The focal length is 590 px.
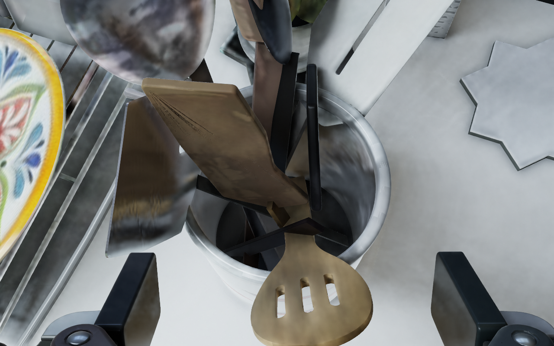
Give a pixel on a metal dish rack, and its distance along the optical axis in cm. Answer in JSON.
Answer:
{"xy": [93, 152], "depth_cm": 54.2}

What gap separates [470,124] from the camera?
0.57m

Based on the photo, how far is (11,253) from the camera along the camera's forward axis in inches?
17.73

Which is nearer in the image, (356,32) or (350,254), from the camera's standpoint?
(350,254)

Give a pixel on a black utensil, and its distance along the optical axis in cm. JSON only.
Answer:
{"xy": [317, 199], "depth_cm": 37.6}

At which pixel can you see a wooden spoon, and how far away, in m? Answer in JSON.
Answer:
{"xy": [288, 271], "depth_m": 0.333}

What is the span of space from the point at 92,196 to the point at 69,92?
0.380 ft

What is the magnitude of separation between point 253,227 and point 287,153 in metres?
0.07

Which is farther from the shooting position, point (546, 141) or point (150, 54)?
point (546, 141)

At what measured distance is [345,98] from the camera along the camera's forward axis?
1.312 ft

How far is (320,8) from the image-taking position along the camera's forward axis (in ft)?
1.59

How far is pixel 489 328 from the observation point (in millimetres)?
133

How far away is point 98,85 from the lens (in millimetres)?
598

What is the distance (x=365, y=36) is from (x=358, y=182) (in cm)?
11.8

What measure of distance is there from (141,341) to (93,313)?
0.61 inches

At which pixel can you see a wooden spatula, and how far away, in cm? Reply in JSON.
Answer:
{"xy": [213, 135], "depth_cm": 31.2}

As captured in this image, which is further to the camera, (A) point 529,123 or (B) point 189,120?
(A) point 529,123

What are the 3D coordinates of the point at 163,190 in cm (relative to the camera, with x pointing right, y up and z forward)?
(-6.2, -0.9, 32.2)

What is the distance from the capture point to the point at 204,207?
0.47m

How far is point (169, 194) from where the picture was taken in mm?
331

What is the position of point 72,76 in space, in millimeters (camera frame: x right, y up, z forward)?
(-210, 99, 603)
